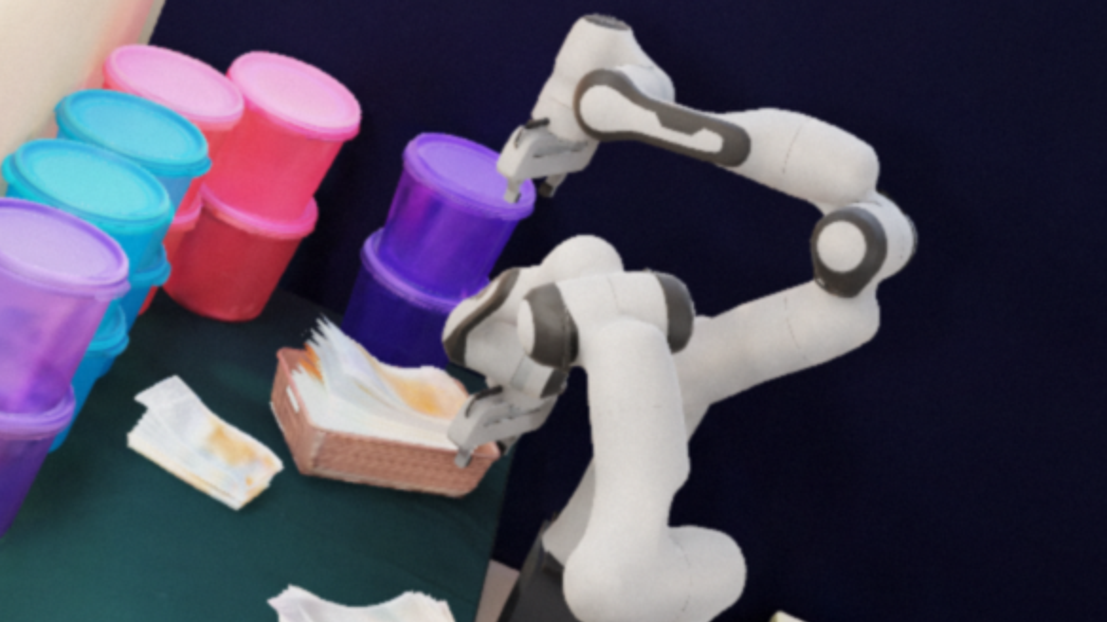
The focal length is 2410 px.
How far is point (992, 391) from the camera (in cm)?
381.3
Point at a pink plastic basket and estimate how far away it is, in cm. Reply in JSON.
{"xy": [378, 459], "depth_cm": 341.6}
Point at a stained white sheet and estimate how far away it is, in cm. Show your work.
Position in the image: (194, 421)
Edge pixels: (151, 387), (262, 477)
Apparent size = √((262 − 151)² + (477 − 387)²) = 143 px
Real size ≈ 19.7 cm
Distance = focal length × real size / apparent size = 2410 × 19.7 / 143 = 332.0 cm
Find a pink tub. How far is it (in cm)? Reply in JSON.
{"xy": [251, 156], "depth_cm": 359.7}
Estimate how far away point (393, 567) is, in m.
3.27
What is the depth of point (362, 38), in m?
3.76
